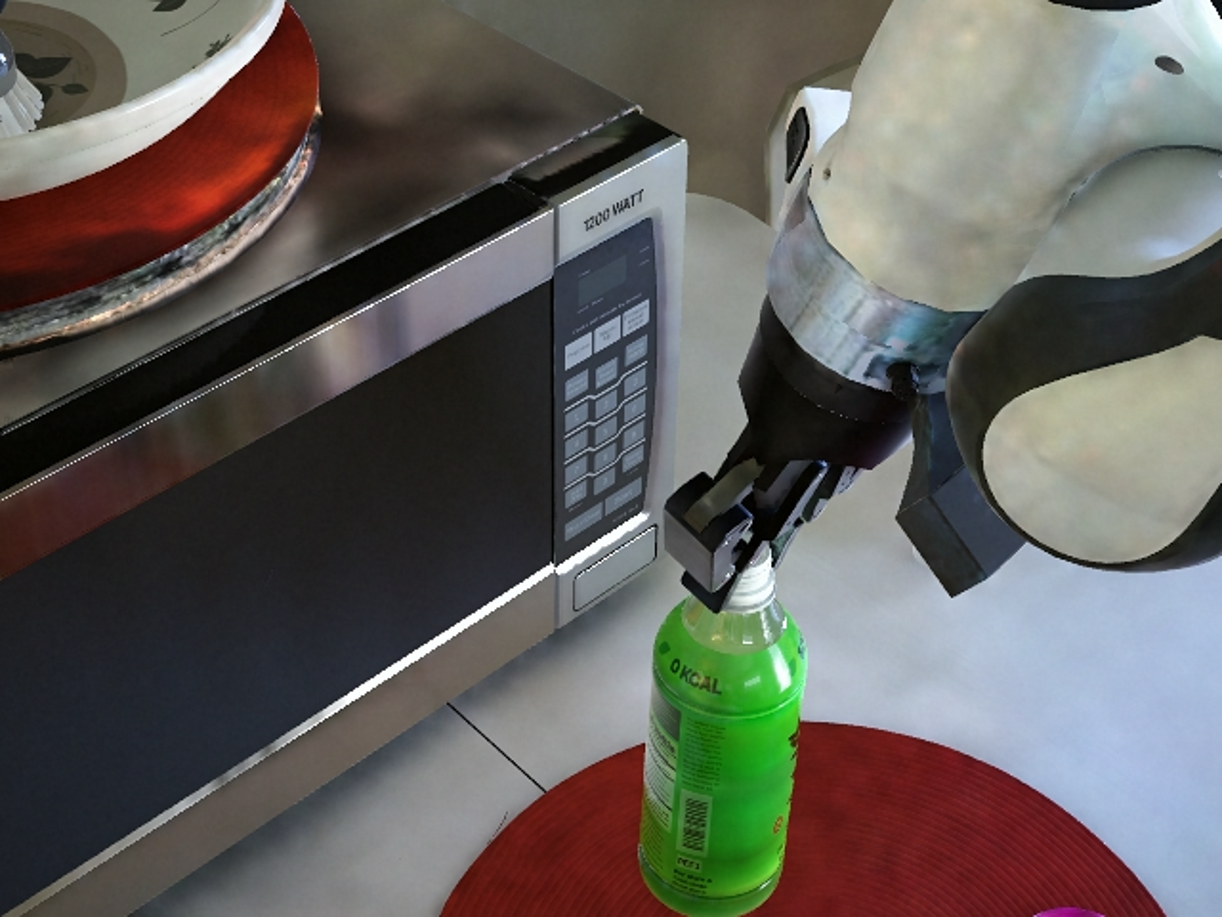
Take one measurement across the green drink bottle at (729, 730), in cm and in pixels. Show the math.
Physical span ≈ 6.6 cm
Edges: (647, 724), (797, 735)
Span in the image = √((797 - 647)² + (735 - 724)²) = 150 px
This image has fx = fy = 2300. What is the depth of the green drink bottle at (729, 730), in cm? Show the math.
Depth = focal length · physical span / span in the image = 2300 · 6.6 / 150 = 101.2 cm
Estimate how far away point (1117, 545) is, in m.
0.67
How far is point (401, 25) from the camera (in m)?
1.19
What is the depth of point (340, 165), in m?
1.09
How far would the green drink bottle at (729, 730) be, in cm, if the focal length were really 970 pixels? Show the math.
Depth = focal length · physical span / span in the image = 970 · 6.6 / 150 = 42.7 cm
